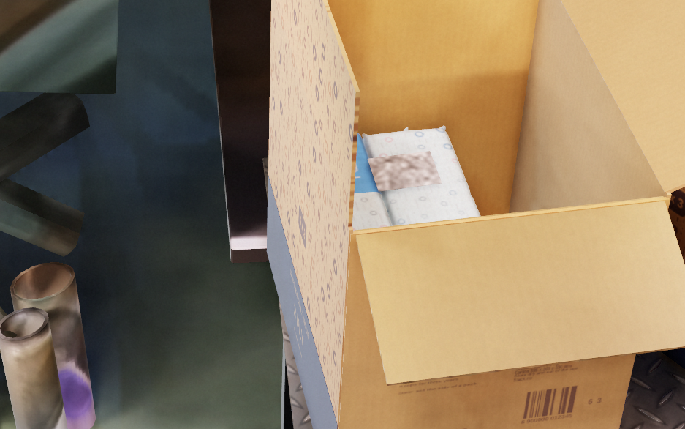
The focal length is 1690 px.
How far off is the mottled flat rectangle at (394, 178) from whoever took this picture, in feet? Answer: About 5.2 feet.
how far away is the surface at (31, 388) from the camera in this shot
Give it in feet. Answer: About 6.4 feet.
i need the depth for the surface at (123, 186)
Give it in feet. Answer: About 8.3 feet.
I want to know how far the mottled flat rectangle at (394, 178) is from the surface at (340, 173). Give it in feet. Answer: About 0.9 feet.
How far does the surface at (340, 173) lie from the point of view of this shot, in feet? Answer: About 4.2 feet.
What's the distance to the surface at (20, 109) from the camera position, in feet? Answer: About 6.4 feet.
